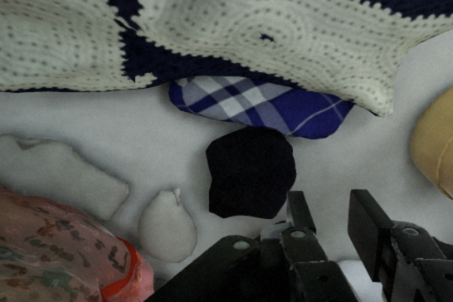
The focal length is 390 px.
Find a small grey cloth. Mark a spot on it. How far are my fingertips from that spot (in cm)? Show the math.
Where the fingertips would meet: pixel (326, 210), depth ≈ 16.9 cm
Small grey cloth: pixel (10, 166), depth ≈ 25.8 cm
Ahead = object depth - fingertip depth = 25.8 - 16.9 = 8.9 cm
Right of the fingertips ≈ -19.2 cm
Down from the fingertips ≈ -2.2 cm
Distance = sqrt(ahead^2 + right^2 + down^2) = sqrt(8.9^2 + (-19.2)^2 + (-2.2)^2) = 21.3 cm
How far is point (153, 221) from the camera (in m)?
0.30
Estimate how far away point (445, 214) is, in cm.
37.2
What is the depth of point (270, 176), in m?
0.27
